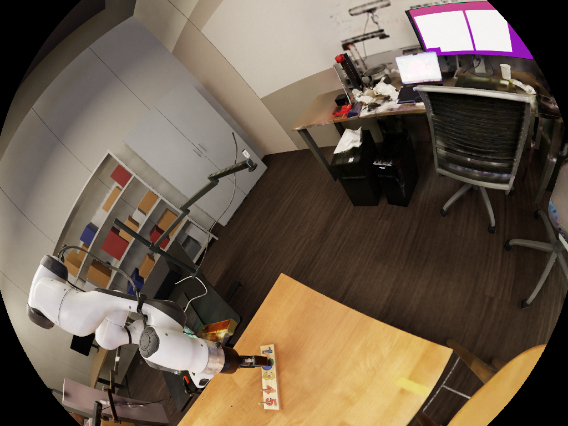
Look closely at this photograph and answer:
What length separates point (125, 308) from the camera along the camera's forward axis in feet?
1.128

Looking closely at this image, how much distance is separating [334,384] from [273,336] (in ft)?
0.829

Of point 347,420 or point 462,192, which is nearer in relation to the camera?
point 347,420

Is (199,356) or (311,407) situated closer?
(199,356)

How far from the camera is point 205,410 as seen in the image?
1.538 feet

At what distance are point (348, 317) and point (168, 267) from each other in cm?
109.4

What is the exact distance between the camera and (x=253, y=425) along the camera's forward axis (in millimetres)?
373

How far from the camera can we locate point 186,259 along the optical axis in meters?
1.226

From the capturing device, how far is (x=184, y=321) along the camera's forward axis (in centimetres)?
41.8

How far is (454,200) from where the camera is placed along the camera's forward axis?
1.019 metres

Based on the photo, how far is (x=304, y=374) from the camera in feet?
1.421

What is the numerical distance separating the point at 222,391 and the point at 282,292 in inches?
17.96

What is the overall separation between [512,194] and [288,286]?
1.646 metres

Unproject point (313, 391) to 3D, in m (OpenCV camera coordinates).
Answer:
(0.077, 0.472, 0.386)

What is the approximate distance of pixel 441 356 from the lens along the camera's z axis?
273 mm

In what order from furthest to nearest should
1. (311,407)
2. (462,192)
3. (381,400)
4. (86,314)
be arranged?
(462,192), (311,407), (381,400), (86,314)

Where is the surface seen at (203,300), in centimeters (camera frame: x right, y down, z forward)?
(-38.7, 42.5, 86.4)
